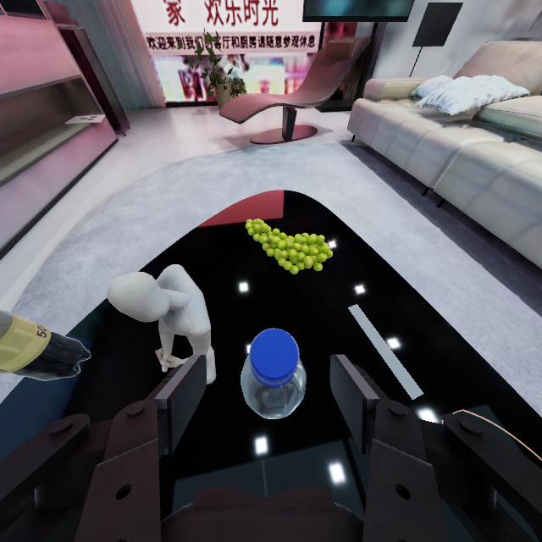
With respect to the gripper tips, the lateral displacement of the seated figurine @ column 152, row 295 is 11.0 cm to the left.
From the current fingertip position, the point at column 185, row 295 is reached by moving 9.6 cm to the left, 2.4 cm up and 10.2 cm forward.
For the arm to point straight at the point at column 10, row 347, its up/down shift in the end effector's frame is 4.0 cm down.
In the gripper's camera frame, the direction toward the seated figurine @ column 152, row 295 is up.
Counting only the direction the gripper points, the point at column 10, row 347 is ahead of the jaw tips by 11.1 cm.
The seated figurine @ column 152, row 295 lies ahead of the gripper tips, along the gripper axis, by 6.6 cm.
